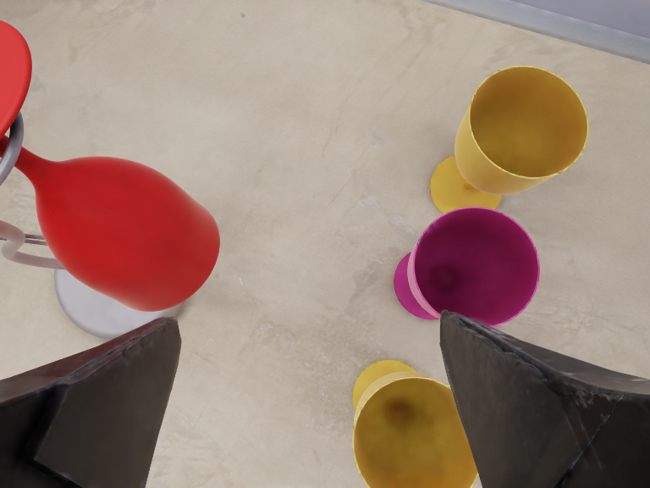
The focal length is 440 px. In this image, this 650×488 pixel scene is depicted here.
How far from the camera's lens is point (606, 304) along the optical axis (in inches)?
17.96

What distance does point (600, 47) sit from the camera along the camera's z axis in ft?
1.70

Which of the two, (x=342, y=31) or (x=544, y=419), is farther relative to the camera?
(x=342, y=31)

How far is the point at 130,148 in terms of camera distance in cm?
50.9

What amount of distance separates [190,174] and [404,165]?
0.24 m

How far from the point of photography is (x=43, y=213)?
0.21 meters

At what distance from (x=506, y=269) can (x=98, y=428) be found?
12.60 inches

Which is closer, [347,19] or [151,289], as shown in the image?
[151,289]

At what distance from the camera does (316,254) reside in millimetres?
478

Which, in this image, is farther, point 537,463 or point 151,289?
point 151,289

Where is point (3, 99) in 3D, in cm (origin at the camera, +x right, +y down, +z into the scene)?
(-10.8, -4.8, 14.6)

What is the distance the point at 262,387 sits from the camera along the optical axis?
459 mm

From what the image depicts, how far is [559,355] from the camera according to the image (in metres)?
0.10

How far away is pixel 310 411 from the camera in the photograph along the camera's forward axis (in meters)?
0.45

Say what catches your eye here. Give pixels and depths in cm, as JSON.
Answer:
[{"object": "pink wine glass", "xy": [436, 275], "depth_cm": 40.7}, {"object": "red wine glass", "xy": [159, 236], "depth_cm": 23.8}, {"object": "yellow wine glass", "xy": [539, 130], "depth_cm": 37.3}]

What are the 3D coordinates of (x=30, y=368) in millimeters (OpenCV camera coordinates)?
(-320, 135, 473)

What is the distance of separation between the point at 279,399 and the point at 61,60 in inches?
18.81

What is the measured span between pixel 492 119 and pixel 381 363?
0.25 m
